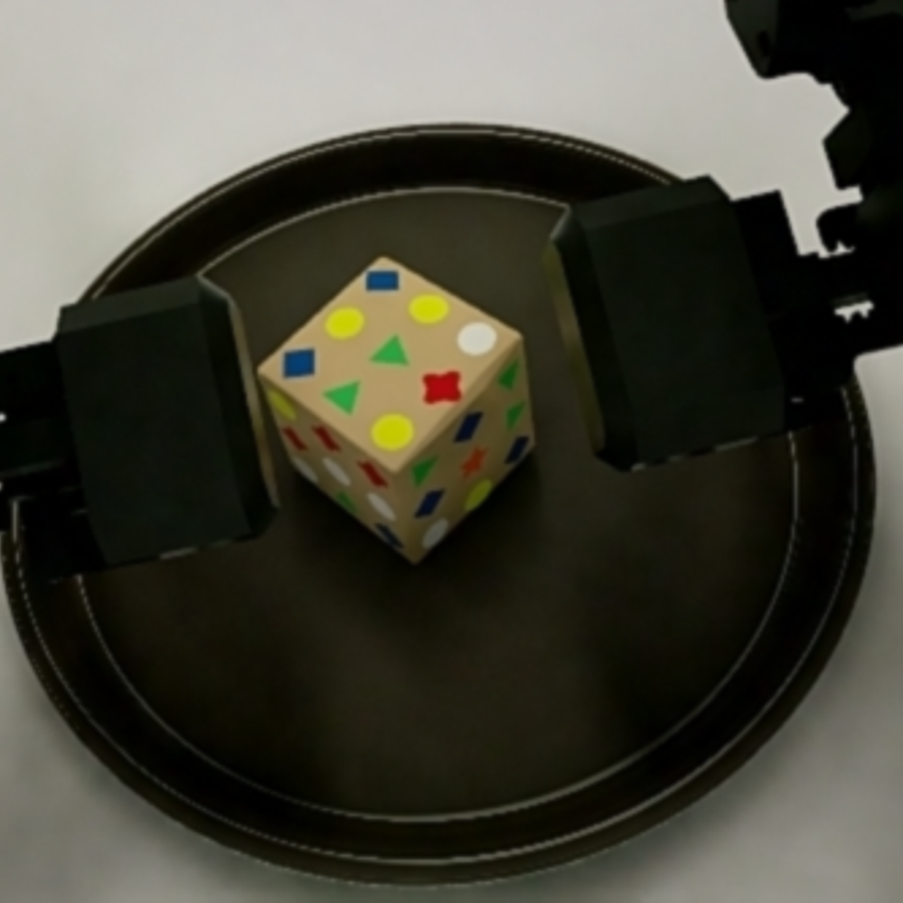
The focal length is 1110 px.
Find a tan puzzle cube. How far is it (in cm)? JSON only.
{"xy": [405, 443], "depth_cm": 29.7}
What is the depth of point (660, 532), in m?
0.336
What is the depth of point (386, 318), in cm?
32.1
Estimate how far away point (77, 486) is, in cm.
26.3
